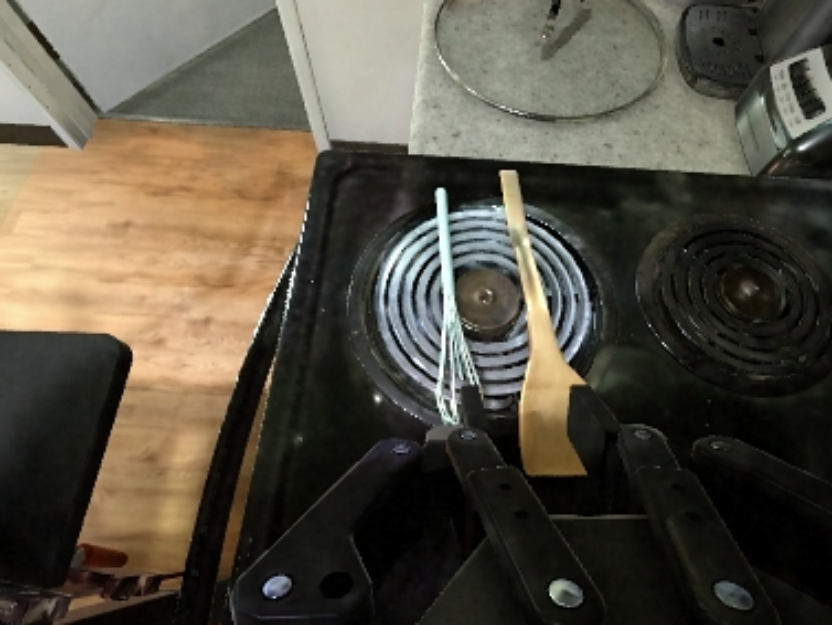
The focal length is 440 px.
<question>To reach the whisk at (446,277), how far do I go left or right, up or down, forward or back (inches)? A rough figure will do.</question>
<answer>left: 1, up: 1 and forward: 9</answer>
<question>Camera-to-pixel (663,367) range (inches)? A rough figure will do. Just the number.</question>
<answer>15</answer>
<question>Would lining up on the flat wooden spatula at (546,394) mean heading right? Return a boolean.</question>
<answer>true</answer>
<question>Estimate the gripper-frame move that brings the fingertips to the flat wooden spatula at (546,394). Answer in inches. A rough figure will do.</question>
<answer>right: 2, down: 3 and forward: 6</answer>
